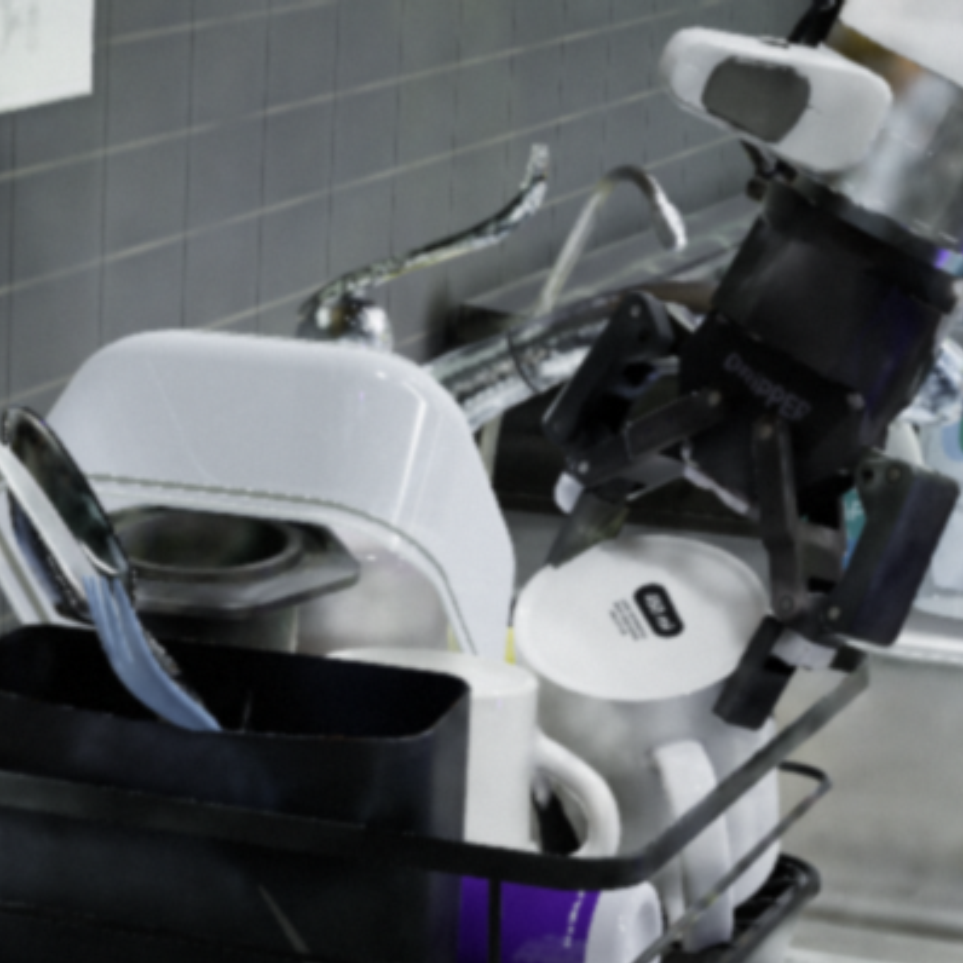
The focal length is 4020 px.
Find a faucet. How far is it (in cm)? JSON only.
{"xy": [349, 310], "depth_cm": 171.9}
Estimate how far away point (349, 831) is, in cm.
116.5
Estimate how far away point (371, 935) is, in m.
1.179
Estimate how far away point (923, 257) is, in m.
1.274
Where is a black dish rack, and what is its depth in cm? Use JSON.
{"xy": [279, 835], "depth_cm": 117.4}
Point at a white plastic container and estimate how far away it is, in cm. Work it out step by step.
Position in the image: (298, 422)
Endpoints: (82, 365), (510, 537)
Size in the image = sqrt((510 - 82)^2 + (537 - 365)^2) = 461 px
True size: about 16.1 cm
Depth = focal length * true size / size in the image = 4020 * 16.1 / 461 = 140.4 cm
